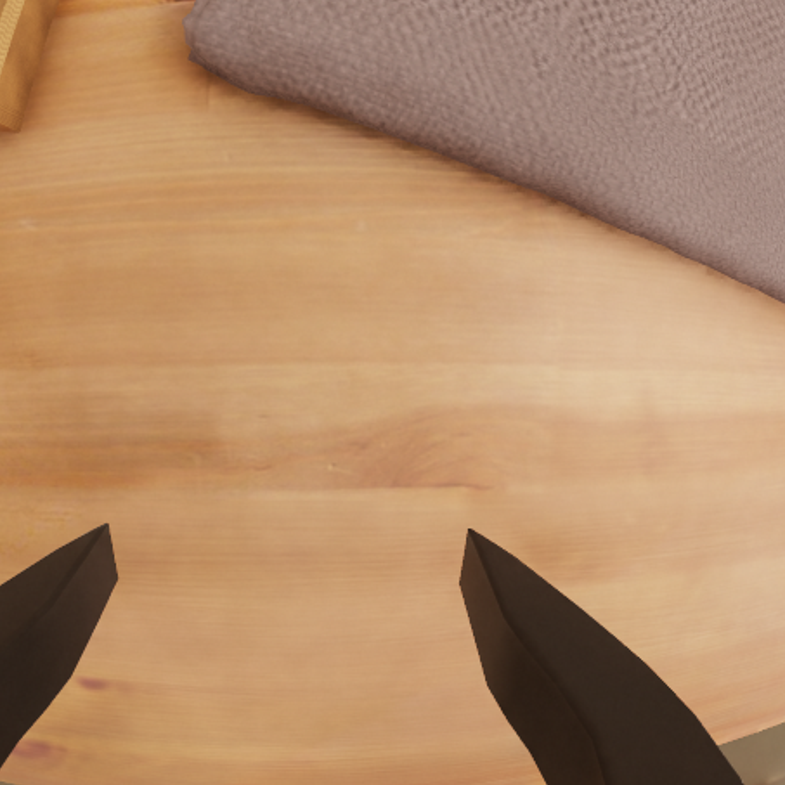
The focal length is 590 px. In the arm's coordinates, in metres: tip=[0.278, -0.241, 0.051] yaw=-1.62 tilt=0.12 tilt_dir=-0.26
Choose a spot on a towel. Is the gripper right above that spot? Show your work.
Towel: at (671, 51)
Going straight down, the gripper lands at: (291, 445)
Gap right in the image ~ 0.143 m
Gap up in the image ~ 0.158 m
Image right, in the arm's axes = (cos(yaw), sin(yaw)) = (cos(-1.62), sin(-1.62)) = (-0.049, -0.999)
Image up, in the arm's axes = (-sin(yaw), cos(yaw)) = (0.999, -0.049)
Move = gap right * image right + gap up * image up = 0.143 * (-0.049, -0.999) + 0.158 * (0.999, -0.049) = (0.151, -0.151) m
Goal = tip + move = (0.278, -0.241) + (0.151, -0.151) = (0.429, -0.392) m
Length of the move = sqrt(0.151**2 + (-0.151)**2) = 0.214 m
Lined up (within 0.02 m)? 0.214 >= 0.02, so no
